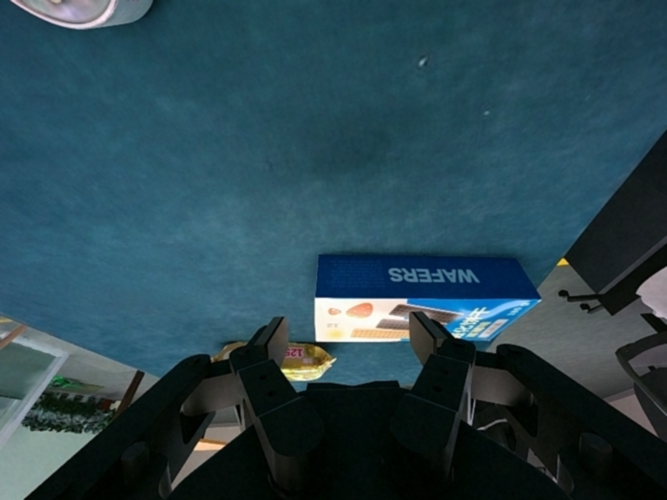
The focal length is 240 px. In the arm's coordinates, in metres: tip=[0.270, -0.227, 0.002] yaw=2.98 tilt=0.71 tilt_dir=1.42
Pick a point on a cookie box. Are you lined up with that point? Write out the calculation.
Cookie box: pixel (469, 304)
Where the gripper would land if lowered straight down: (341, 222)
Error right in the image ≈ 0.116 m
Error up in the image ≈ -0.062 m
Image right, in the arm's axes = (cos(yaw), sin(yaw)) = (cos(2.98), sin(2.98)) = (-0.987, 0.161)
Image up, in the arm's axes = (-sin(yaw), cos(yaw)) = (-0.161, -0.987)
Move = error right × image right + error up × image up = 0.116 × (-0.987, 0.161) + (-0.062) × (-0.161, -0.987) = (-0.105, 0.080) m
New position = tip + move = (0.270, -0.227) + (-0.105, 0.080) = (0.165, -0.147) m
Length of the move = √((-0.105)² + 0.080²) = 0.132 m
Lined up (within 0.02 m)? 0.132 ≥ 0.02, so no
